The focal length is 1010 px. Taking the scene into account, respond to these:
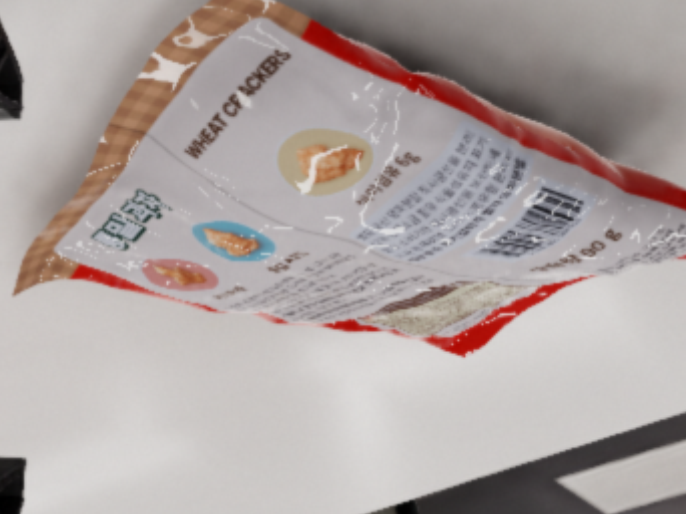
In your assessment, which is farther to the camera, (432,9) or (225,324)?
(225,324)

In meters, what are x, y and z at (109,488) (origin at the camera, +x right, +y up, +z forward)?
(-0.134, -0.133, 0.581)

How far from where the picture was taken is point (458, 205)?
28.6 centimetres

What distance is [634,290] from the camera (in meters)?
0.47

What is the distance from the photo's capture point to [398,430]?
57.0 cm

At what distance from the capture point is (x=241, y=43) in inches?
9.77

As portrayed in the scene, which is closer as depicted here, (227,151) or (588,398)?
(227,151)

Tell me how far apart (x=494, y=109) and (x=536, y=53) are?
1.74 inches

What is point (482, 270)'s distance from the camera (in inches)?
12.92

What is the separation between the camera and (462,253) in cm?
30.8

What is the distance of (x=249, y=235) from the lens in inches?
11.99

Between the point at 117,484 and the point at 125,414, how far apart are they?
0.10 m

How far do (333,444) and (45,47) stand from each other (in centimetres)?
34.5

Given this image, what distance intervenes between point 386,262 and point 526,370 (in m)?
0.23

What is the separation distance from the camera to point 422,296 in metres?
0.36

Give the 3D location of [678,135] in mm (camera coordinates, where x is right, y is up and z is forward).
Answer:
(121, 44, 366)

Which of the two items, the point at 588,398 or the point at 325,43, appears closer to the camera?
the point at 325,43
